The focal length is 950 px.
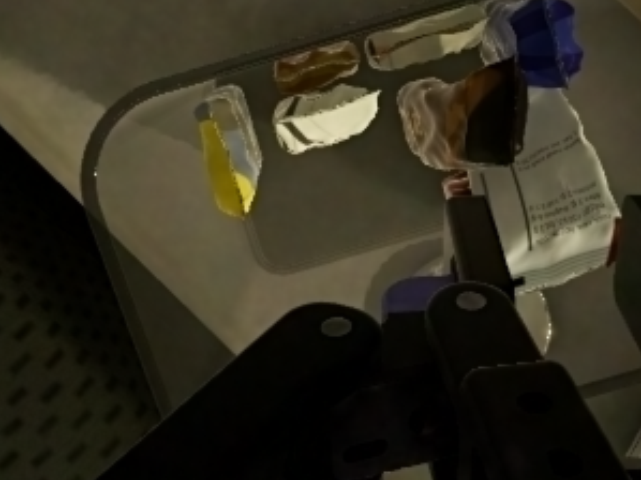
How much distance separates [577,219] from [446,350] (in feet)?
0.637

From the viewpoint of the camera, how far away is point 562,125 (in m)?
0.323

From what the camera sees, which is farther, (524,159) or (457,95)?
(524,159)

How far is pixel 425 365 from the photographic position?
12.3 centimetres

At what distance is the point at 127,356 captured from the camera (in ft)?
1.671

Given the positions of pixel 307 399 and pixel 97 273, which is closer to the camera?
pixel 307 399

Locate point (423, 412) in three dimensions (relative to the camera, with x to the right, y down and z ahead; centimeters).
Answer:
(1.4, 2.3, 12.5)

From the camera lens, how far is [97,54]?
362mm

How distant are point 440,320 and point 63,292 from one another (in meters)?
0.414

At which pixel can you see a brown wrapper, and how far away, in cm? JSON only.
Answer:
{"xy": [464, 110], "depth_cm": 27.2}

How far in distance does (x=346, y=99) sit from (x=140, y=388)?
26.4cm

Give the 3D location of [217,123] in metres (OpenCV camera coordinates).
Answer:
(-0.031, -0.035, 0.285)

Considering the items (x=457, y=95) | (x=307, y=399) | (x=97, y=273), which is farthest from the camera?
(x=97, y=273)

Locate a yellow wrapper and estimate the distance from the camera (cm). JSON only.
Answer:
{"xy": [230, 125], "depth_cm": 28.9}

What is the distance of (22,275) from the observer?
48.6 cm

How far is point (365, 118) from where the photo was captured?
0.284m

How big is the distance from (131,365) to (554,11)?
0.312 m

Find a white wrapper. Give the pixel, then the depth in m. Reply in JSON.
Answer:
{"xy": [307, 127], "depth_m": 0.281}

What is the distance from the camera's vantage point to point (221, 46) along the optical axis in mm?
361

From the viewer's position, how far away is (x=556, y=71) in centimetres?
28.6
